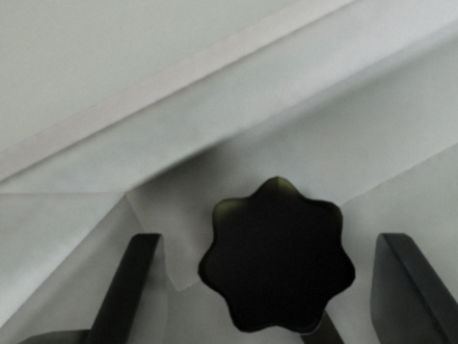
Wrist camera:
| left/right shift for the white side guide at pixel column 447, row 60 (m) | 0.04 right |
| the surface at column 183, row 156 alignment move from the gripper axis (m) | 0.02 left, 0.02 up |
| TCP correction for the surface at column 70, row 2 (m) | 0.04 left, 0.05 up |
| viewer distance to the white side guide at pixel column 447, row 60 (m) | 0.11 |
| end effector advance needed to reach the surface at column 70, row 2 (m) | 0.02 |
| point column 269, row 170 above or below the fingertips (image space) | above |
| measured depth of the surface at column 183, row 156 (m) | 0.10 |
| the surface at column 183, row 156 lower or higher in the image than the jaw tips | higher |
